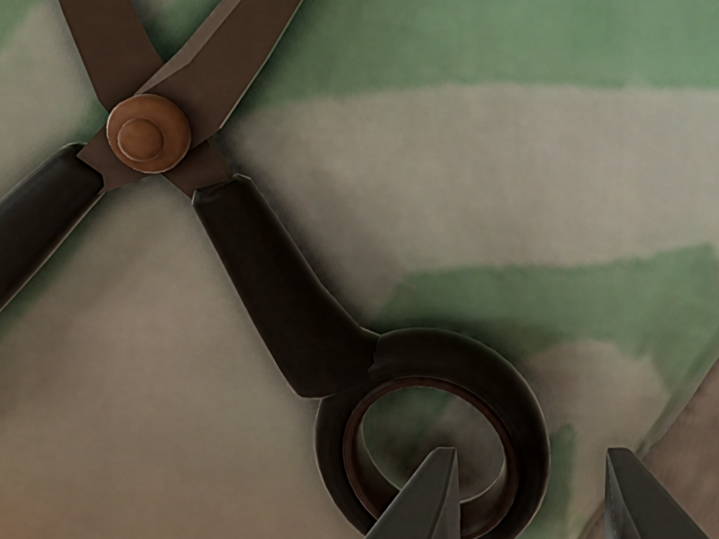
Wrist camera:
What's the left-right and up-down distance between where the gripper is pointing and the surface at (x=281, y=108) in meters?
Left: 0.033 m, up: 0.050 m
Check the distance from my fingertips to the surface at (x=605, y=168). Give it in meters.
About 0.044 m
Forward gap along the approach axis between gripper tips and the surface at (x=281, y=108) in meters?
About 0.012 m
